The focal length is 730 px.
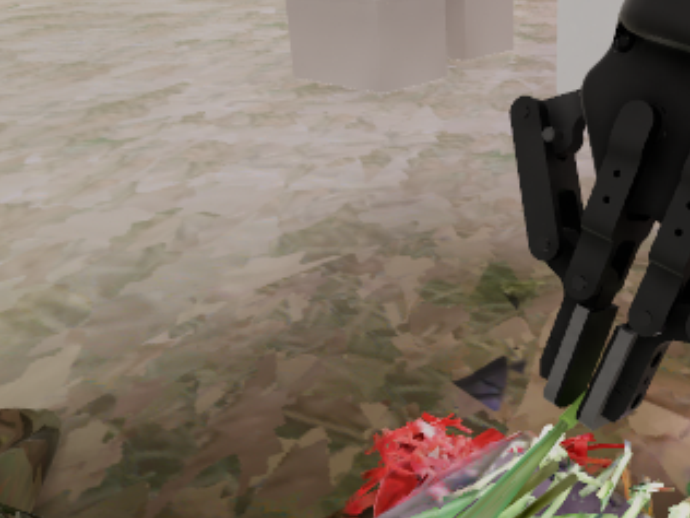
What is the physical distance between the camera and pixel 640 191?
0.731 feet

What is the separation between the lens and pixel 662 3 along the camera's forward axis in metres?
0.192

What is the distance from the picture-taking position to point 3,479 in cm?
83.8

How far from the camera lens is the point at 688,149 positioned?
21.1 cm

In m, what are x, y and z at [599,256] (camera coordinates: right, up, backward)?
(0.084, 0.001, -0.233)

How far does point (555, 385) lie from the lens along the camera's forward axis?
24.7 centimetres

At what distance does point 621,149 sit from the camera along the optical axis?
0.220m

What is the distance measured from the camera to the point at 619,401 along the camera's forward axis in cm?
23.5

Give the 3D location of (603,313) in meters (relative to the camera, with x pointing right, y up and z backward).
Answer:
(0.089, -0.019, -0.243)

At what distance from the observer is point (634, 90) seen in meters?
0.223

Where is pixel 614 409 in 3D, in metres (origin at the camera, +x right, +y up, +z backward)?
(0.090, -0.050, -0.236)

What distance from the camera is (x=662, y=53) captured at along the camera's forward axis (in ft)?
0.704

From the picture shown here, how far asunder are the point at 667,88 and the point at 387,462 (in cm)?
41.6

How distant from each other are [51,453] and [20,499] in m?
0.107
